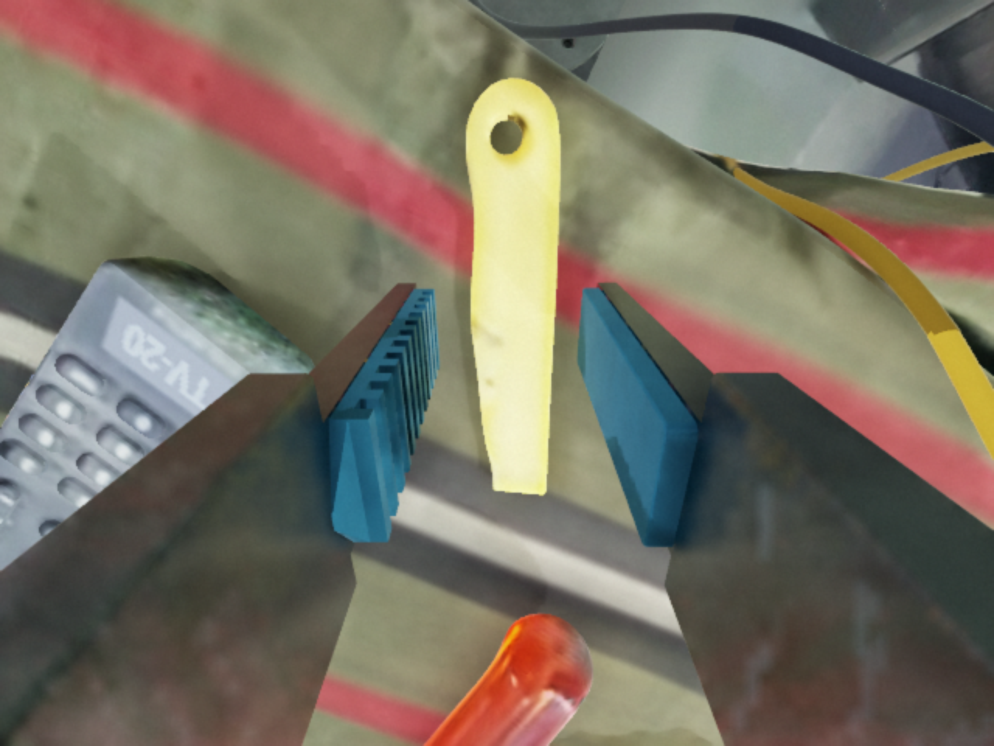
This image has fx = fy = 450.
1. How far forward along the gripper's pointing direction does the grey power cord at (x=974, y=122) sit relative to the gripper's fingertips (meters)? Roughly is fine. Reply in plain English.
In the pointing direction, the distance still to close between the jaws and the grey power cord at (x=974, y=122) is 0.08m.
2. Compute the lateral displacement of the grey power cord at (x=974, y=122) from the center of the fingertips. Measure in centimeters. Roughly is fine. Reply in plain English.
Measured sideways from the fingers, the position of the grey power cord at (x=974, y=122) is 14cm to the right.
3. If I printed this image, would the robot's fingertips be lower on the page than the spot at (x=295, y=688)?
No.
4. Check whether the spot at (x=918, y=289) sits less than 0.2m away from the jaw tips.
Yes
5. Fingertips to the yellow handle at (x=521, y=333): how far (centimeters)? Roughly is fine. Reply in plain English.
From the end effector fingertips to the yellow handle at (x=521, y=333) it is 1cm.
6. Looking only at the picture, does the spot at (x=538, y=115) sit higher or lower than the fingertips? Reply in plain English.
In the picture, the spot at (x=538, y=115) appears higher than the fingertips.
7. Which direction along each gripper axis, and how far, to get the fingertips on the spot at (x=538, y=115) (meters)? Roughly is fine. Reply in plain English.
The fingertips will meet the spot at (x=538, y=115) after a gripper-frame move of 0.01m to the right, 0.04m up and 0.01m forward.
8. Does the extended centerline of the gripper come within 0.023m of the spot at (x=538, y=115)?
No
